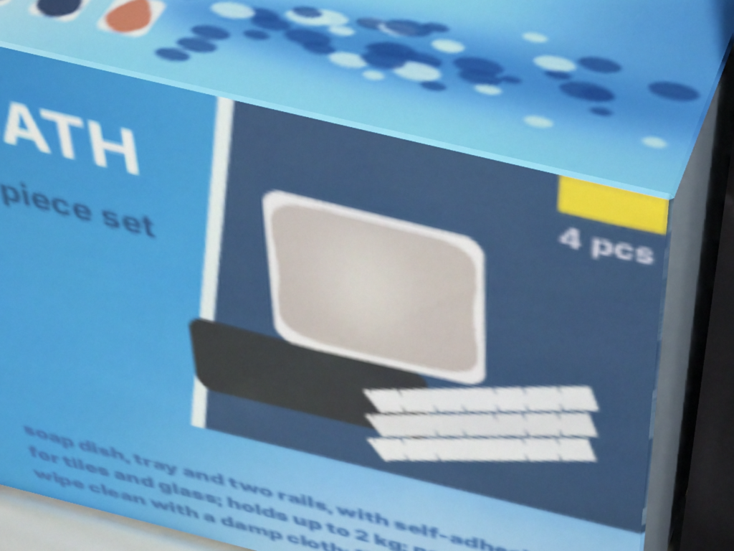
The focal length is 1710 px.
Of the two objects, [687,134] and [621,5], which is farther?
[621,5]

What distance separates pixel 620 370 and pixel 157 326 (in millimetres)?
100

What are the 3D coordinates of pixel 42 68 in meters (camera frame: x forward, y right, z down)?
(0.323, -0.061, -0.039)

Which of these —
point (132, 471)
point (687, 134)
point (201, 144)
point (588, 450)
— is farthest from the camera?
point (132, 471)

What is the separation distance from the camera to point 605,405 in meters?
0.334

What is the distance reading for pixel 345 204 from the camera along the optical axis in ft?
1.044

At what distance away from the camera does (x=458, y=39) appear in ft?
1.048

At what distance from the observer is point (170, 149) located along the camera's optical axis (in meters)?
0.325

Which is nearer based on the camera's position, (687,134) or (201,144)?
(687,134)

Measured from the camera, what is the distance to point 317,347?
34.9cm

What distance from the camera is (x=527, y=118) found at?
0.304m

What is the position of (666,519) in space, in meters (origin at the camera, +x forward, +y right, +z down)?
(0.394, 0.069, 0.056)

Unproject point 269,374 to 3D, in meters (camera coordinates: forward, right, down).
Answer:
(0.360, -0.020, 0.021)

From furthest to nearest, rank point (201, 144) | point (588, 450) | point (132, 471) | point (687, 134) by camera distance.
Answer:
1. point (132, 471)
2. point (588, 450)
3. point (201, 144)
4. point (687, 134)

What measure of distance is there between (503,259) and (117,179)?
7.9 centimetres

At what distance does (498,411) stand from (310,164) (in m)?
0.068

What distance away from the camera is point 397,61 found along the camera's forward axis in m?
0.316

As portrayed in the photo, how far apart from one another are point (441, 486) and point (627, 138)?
10.3cm

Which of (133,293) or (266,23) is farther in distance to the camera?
(133,293)

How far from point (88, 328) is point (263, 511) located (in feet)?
0.207

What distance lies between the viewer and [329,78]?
1.027 ft

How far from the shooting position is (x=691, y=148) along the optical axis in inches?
11.74

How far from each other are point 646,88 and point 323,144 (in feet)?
0.194
